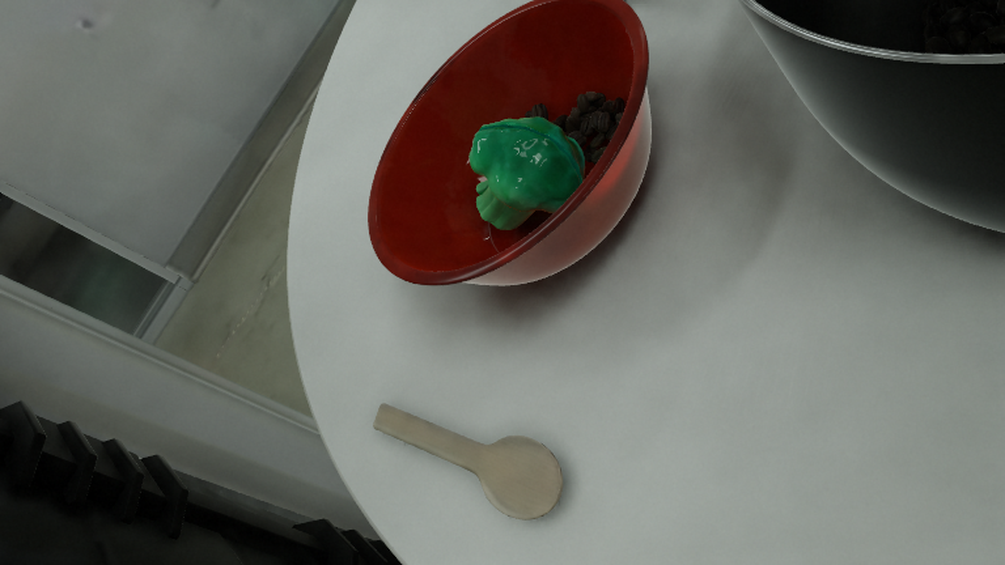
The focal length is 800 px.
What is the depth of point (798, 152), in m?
0.326
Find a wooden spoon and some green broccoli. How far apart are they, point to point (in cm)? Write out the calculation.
Wooden spoon: at (531, 474), depth ≈ 33.0 cm
Green broccoli: at (531, 171), depth ≈ 36.0 cm
Gap in the image plane ≈ 12.9 cm
Depth gap = 36.0 - 33.0 = 3.0 cm
Distance = √(gap in the image plane² + depth gap²) = √(12.9² + 3.0²) = 13.2 cm
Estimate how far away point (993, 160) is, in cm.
20.7
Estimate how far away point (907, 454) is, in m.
0.245
